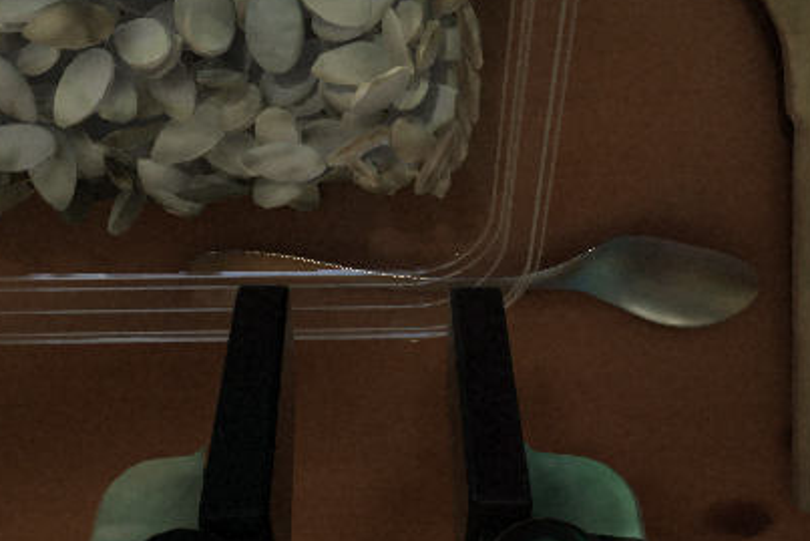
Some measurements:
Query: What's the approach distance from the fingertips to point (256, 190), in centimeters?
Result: 8.7 cm ahead.
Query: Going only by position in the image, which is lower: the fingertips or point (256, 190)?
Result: The fingertips are lower in the image.
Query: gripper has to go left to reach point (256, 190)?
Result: Yes.
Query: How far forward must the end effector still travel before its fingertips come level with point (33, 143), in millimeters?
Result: 79 mm more.
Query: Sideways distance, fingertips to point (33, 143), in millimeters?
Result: 71 mm to the left or so.
